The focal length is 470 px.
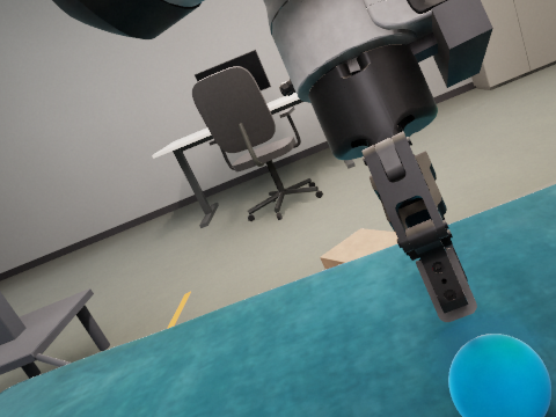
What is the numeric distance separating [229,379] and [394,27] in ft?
1.238

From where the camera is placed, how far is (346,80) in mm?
279

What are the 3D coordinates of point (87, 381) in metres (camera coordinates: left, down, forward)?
(0.237, 0.220, 0.640)

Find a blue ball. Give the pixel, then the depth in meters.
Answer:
(481, 385), 0.265 meters

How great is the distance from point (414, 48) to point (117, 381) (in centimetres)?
51.9

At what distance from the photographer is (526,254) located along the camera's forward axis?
0.460 m

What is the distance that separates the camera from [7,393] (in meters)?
0.720

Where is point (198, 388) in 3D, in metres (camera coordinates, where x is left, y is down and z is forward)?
(0.079, 0.187, 0.506)

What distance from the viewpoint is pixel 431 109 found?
0.926 ft

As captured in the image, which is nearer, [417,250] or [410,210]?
[417,250]

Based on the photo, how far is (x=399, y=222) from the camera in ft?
0.775

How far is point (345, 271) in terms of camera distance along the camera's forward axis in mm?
606

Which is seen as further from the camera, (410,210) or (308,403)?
(308,403)

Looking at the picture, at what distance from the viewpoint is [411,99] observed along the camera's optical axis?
0.900 feet

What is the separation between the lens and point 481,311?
0.410 metres

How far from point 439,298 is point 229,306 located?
45.2 cm

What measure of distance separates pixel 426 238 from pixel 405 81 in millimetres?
101
